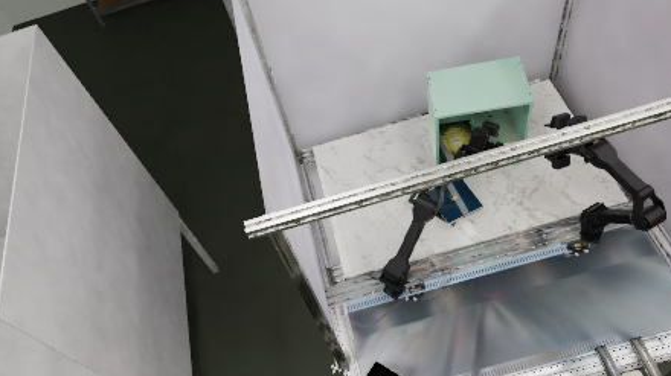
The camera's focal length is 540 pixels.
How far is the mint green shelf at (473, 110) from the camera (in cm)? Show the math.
Real size ≈ 38.1 cm
Edges: (428, 119), (533, 100)
Apparent size = √((533 - 428)² + (119 - 100)²) = 107 px
Distance = focal length × real size / apparent size = 540 × 38.1 / 107 = 192.3 cm
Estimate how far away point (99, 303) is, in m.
1.614
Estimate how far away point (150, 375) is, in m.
1.811
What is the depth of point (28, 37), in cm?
176.0
